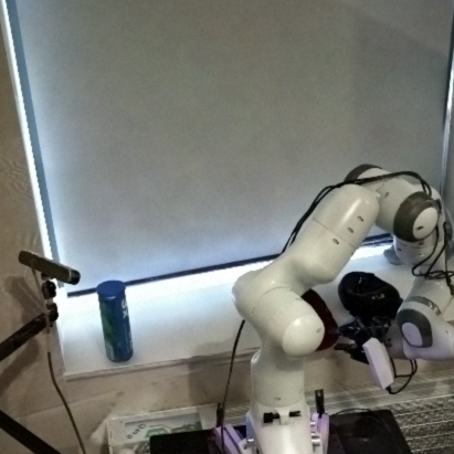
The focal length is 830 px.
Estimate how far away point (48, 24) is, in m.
2.179
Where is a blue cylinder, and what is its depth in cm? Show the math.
Position in the image: (122, 340)
Endpoints: (102, 329), (130, 325)
Size in pixels = √((130 − 102)² + (329 − 325)²) = 28 px
Physical size ≈ 7.2 cm
Distance from the camera = focal length × physical size ÷ size in pixels = 830 × 7.2 ÷ 28 = 213.4 cm
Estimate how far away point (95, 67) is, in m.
2.241
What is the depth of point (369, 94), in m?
2.442
